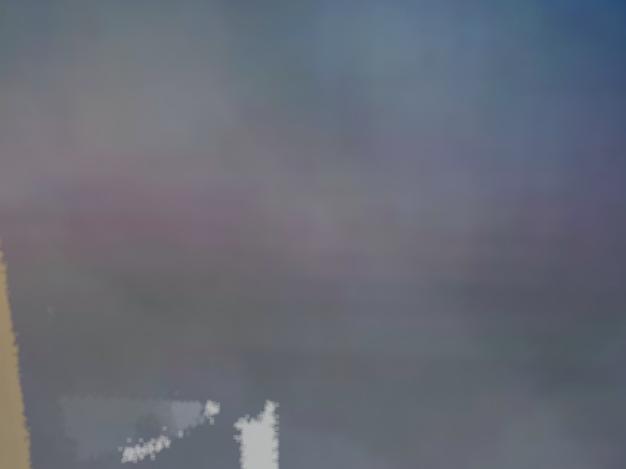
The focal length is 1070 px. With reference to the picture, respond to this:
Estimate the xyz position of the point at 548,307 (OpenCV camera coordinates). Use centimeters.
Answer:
(1.4, 0.4, 6.3)

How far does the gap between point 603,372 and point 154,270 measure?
0.028m

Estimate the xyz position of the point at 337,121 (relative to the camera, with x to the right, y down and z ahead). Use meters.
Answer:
(0.001, -0.006, 0.061)

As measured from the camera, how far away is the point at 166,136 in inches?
2.47

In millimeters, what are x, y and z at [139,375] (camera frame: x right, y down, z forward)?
(-11, 9, 68)

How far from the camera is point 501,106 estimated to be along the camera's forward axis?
60 millimetres

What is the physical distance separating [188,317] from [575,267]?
0.077ft

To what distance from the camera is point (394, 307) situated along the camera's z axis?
6.4cm

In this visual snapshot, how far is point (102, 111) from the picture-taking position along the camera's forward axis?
63 millimetres

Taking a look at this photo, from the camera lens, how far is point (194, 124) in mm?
62

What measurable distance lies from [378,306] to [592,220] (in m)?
0.014

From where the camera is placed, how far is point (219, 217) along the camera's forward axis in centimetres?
6.4

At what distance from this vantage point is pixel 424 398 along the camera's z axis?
0.217ft

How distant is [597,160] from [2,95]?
1.35 inches

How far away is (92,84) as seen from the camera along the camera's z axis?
62 mm

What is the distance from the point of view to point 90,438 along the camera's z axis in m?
0.070
